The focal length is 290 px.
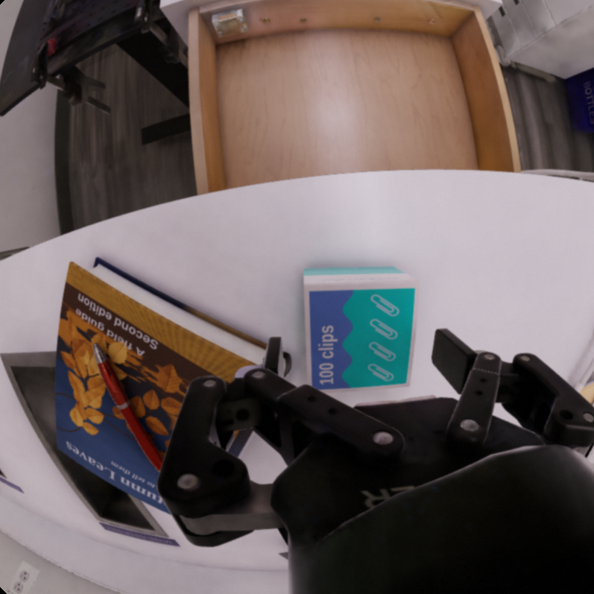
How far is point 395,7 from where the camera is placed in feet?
0.756

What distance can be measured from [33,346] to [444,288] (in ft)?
1.471

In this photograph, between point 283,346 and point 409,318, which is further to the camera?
point 283,346

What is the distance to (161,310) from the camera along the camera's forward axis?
211mm

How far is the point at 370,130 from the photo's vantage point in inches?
13.14

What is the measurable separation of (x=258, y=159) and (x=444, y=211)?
243 millimetres

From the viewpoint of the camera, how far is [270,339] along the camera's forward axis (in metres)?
0.148

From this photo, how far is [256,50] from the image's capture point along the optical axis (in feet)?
0.998

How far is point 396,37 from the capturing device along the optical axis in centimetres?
29.1

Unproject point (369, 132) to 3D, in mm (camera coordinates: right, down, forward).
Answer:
(92, -216, 334)

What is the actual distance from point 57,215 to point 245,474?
141.5cm

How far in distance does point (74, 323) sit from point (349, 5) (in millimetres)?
461

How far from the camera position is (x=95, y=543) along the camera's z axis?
373 mm

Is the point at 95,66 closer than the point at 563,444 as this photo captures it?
No

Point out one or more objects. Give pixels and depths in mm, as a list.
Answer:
- red pen [127,412]: 201 mm

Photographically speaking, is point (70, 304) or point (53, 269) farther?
point (53, 269)

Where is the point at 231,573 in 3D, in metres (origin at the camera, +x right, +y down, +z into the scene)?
(-0.127, 0.498, 0.355)

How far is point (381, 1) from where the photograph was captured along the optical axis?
0.726 feet
